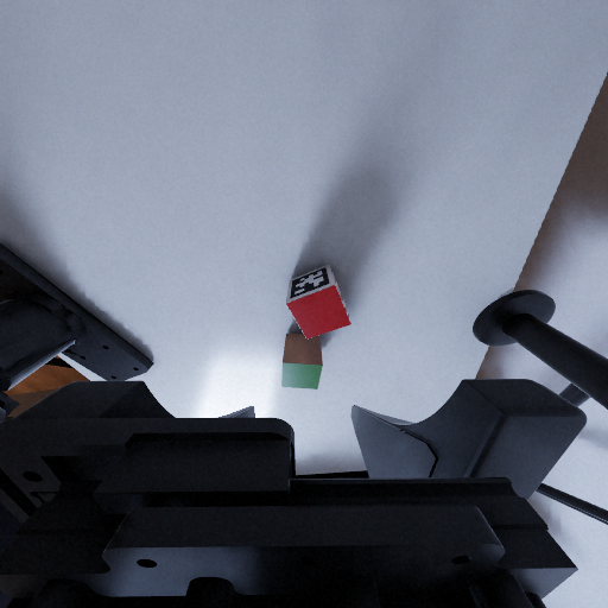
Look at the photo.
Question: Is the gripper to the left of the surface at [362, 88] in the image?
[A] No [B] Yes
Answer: B

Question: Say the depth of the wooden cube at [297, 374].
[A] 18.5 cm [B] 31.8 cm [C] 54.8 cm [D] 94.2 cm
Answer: A

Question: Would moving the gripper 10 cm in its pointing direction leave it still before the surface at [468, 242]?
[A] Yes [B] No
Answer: B

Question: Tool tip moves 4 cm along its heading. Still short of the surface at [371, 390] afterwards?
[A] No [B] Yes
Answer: B

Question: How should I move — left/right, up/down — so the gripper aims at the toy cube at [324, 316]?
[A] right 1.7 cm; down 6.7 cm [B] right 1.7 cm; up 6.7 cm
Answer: B

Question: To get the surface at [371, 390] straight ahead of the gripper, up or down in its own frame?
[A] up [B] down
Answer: B

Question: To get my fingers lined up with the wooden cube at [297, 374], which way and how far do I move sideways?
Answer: Left 0.5 cm.

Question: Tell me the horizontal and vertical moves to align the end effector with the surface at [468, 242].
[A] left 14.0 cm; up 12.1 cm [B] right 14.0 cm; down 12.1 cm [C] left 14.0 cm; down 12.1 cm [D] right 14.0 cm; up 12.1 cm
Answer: D

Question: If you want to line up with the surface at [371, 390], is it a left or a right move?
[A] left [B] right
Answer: B

